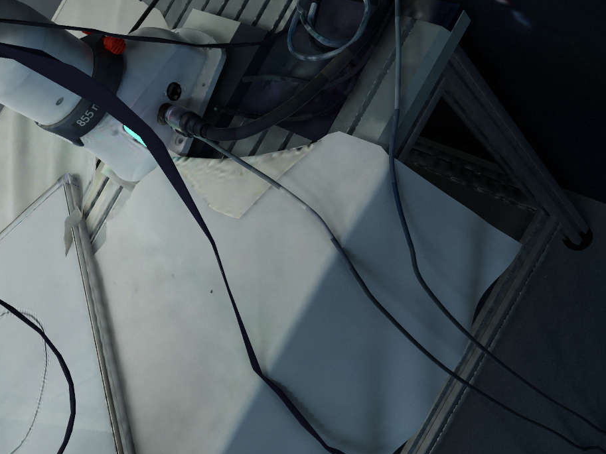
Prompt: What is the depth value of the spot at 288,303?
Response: 72.8 cm

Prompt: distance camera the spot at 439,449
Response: 134.5 cm

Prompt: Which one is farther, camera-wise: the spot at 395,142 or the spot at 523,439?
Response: the spot at 523,439

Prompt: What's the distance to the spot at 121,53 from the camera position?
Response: 78.8 cm

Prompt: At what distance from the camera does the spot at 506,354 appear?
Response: 133.3 cm

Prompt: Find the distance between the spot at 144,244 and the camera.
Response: 88.2 cm

